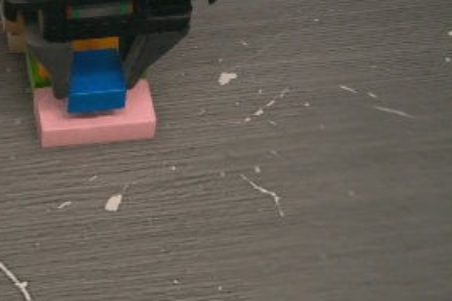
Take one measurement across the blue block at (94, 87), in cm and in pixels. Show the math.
Physical size ≈ 3.2 cm
Edges: (90, 49), (97, 110)
Apparent size = √((97 − 90)² + (110 − 49)²) = 61 px
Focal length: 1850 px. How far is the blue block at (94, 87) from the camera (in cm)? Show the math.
Depth = focal length × physical size / apparent size = 1850 × 3.2 / 61 = 97.0 cm
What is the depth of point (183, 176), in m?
0.95
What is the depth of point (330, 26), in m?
1.02
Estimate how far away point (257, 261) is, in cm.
92.5
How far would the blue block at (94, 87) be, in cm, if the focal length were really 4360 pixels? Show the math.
Depth = focal length × physical size / apparent size = 4360 × 3.2 / 61 = 228.7 cm
